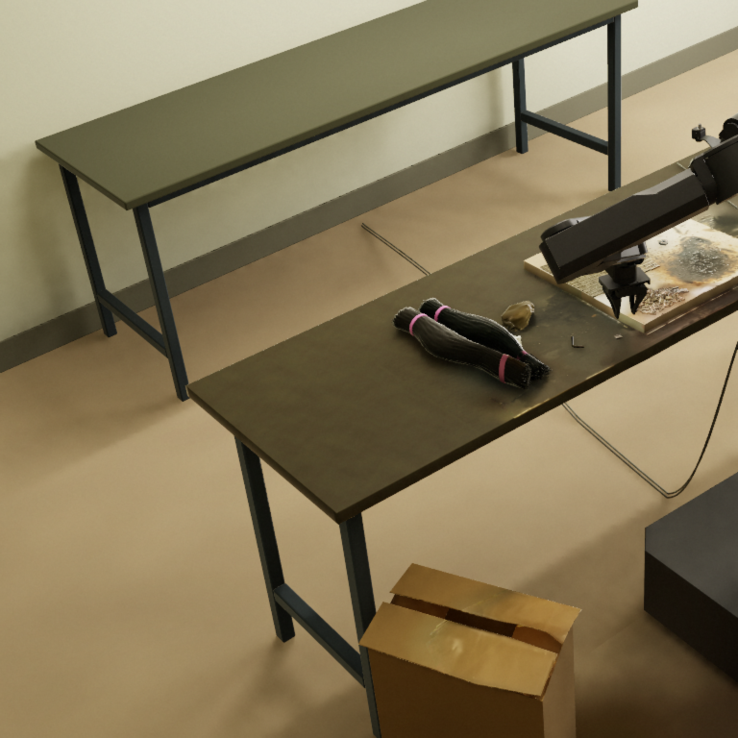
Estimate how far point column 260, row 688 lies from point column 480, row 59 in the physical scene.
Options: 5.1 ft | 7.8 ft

7.8 ft

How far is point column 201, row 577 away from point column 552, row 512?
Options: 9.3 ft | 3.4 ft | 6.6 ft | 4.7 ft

3.4 ft

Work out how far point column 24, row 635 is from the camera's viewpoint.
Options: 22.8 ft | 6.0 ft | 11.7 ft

11.7 ft

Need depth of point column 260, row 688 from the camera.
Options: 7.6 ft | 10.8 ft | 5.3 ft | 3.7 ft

10.8 ft

